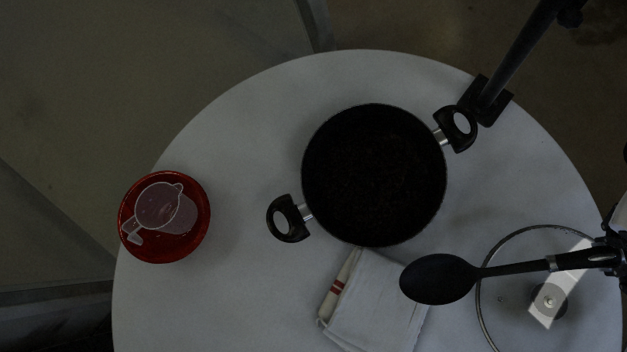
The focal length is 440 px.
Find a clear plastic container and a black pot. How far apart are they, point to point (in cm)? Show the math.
Clear plastic container: pixel (160, 204), depth ~ 80.6 cm
Black pot: pixel (313, 186), depth ~ 81.6 cm
Offset across the image ~ 28.4 cm
Depth offset = 81.6 - 80.6 = 1.0 cm
Straight-line distance = sqrt(offset across the image**2 + depth offset**2) = sqrt(28.4**2 + 1.0**2) = 28.4 cm
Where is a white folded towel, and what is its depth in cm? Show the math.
Location: (356, 313)
Opposite edges: (330, 288), (420, 330)
Apparent span = sqrt((420 - 330)**2 + (330 - 288)**2) = 99 px
True span ~ 16.8 cm
Distance = focal length * true span / apparent span = 440 * 16.8 / 99 = 74.7 cm
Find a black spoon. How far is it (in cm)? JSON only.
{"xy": [435, 272], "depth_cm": 66.4}
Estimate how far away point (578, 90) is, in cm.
157.0
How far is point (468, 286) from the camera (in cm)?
64.1
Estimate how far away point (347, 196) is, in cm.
80.9
